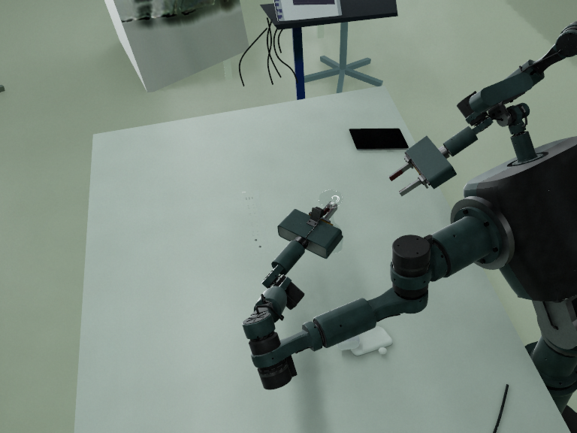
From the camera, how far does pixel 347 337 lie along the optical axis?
3.634 feet

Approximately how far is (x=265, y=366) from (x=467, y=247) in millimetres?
471

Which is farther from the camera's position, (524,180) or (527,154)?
(527,154)

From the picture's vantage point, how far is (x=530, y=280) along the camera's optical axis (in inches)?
47.78

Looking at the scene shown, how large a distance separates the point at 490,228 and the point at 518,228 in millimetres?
65

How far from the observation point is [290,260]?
1.380 m

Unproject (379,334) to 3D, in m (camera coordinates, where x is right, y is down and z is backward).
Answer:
(0.241, 0.310, -1.466)

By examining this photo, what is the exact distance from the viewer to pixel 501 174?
1203mm

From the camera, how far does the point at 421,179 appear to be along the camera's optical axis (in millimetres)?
1523

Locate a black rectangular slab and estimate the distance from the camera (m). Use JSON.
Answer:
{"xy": [375, 138], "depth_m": 2.105}

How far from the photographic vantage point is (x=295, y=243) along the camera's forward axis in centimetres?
140.5

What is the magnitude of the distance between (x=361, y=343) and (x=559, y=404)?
544 mm

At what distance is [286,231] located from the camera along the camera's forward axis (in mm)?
1451

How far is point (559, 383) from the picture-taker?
141.8 cm

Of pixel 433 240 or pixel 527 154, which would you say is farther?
pixel 527 154

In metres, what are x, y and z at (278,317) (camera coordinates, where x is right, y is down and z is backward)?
(-0.021, 0.213, -1.171)

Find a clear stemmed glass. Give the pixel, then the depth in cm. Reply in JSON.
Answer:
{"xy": [336, 198], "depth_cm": 148.7}

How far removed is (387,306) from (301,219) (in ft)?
1.339

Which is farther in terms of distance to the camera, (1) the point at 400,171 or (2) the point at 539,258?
(1) the point at 400,171
